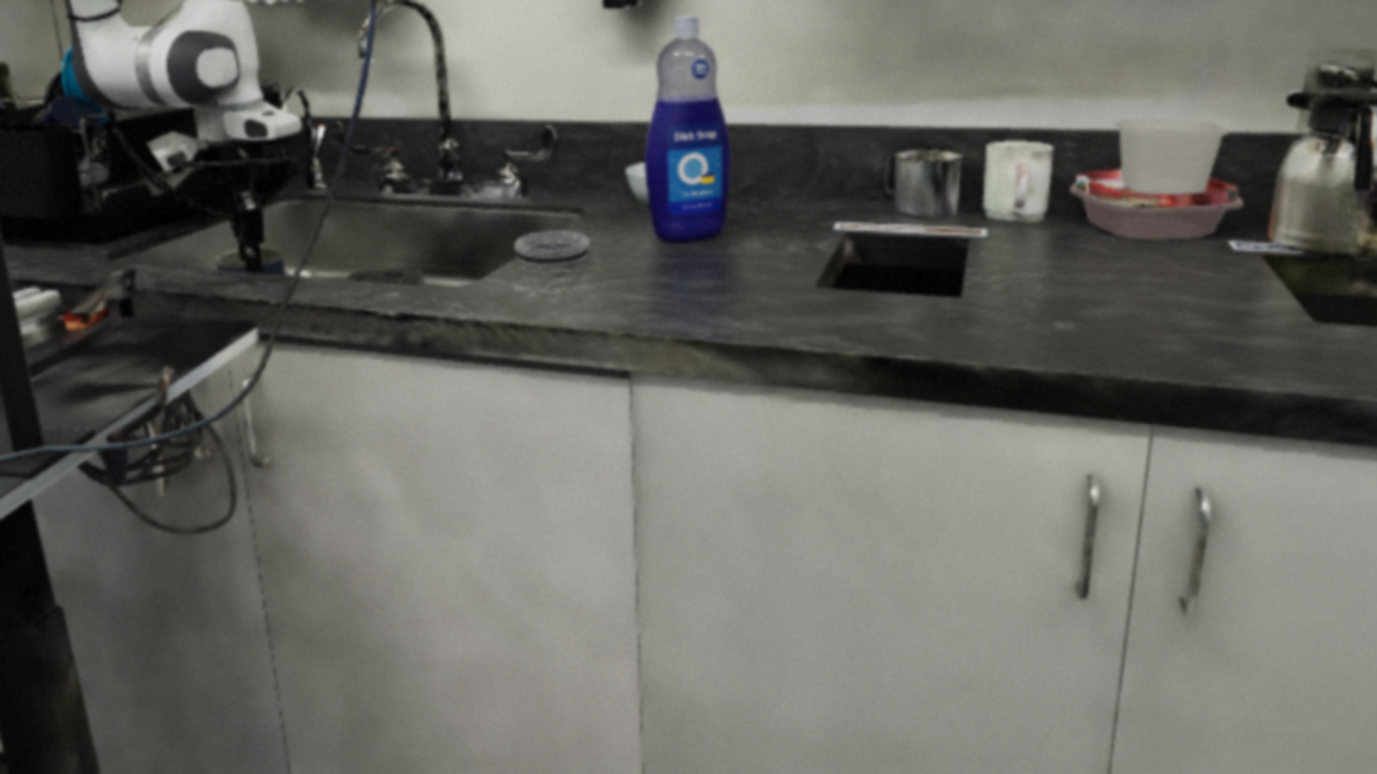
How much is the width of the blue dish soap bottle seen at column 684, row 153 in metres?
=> About 0.10 metres.
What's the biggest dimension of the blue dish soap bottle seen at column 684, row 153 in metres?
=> It measures roughly 0.24 metres.
